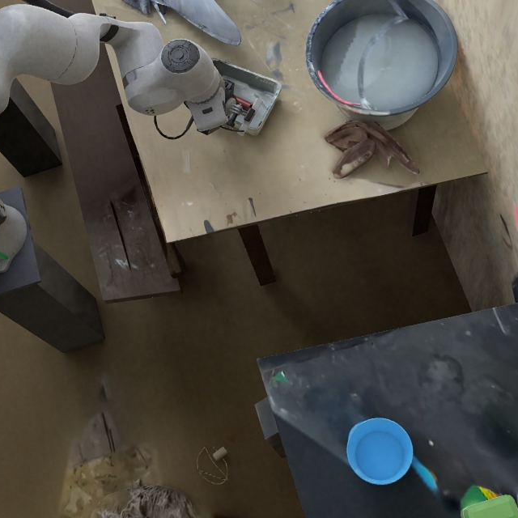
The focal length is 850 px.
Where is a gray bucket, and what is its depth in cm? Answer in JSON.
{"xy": [421, 45], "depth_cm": 177.1}
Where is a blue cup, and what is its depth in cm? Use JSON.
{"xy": [389, 455], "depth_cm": 168.4}
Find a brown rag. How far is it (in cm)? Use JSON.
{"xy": [357, 145], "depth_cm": 181.7}
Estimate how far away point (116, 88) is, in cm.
231.7
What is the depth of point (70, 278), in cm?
234.5
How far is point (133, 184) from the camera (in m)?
2.214
